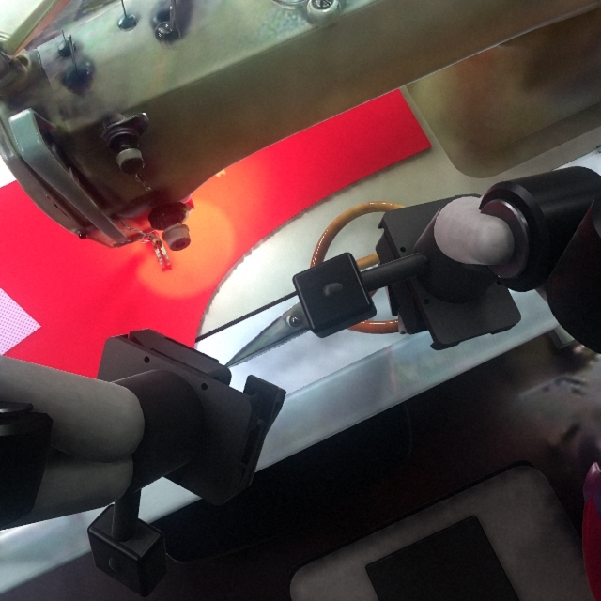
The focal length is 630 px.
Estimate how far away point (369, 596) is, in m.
1.006
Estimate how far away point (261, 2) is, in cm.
37.6
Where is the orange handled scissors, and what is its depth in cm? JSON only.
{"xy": [285, 326], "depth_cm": 52.9}
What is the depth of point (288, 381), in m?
0.550
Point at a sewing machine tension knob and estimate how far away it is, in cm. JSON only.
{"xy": [177, 237], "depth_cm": 44.9}
